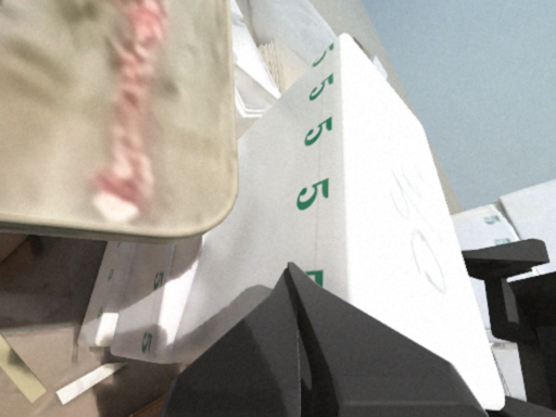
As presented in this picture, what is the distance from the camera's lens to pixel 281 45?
97.0 cm

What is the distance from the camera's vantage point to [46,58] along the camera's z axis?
110mm

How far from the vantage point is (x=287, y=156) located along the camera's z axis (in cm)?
18.6

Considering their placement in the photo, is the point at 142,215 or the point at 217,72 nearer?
the point at 142,215

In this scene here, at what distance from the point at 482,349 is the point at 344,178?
0.134 meters

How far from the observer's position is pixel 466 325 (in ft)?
0.479

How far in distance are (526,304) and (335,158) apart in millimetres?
235

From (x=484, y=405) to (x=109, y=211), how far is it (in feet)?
0.660

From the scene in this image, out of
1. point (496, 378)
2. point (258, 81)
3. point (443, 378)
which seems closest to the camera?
point (443, 378)

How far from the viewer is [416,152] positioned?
0.217m

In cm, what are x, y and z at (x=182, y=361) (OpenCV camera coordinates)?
(-7.0, 11.3, 18.5)

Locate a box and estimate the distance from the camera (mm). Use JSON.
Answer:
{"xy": [96, 323], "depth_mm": 335}

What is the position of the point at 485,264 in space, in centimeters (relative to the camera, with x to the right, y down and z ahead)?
(19.0, 5.1, 23.0)

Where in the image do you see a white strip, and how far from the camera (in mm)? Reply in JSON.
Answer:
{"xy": [86, 381], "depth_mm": 406}

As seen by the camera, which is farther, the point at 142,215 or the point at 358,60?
the point at 358,60

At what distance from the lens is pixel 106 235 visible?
0.106m

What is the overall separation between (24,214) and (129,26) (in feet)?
0.404

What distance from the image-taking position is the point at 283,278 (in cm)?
9.1

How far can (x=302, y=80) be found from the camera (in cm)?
23.3
